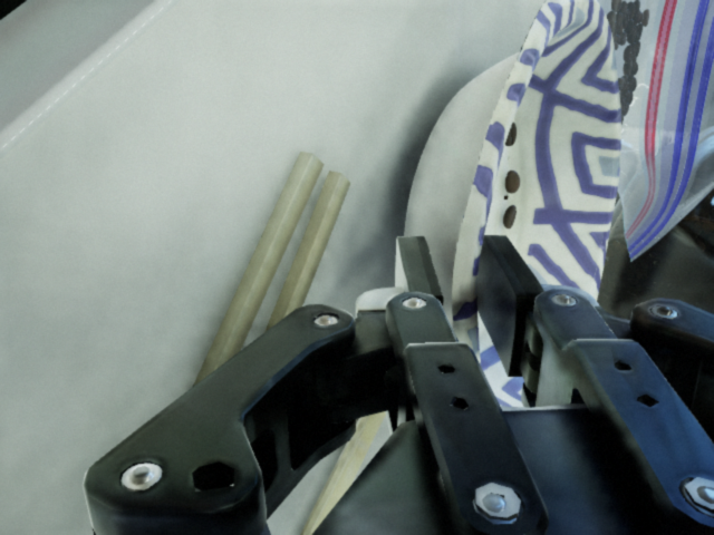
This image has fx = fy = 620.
Q1. Camera-to-spot at pixel (162, 383) range? Round it.
A1. ~0.13 metres.

Q2. What's the distance to the wooden chopstick @ (333, 202) from the camera position? Round it.
A2. ~0.15 metres.

Q3. Estimate the camera's range to the wooden stick @ (251, 290). Round it.
A3. ~0.14 metres.

Q4. Camera distance of the spot at pixel (108, 525)? Round it.
A4. ~0.08 metres.

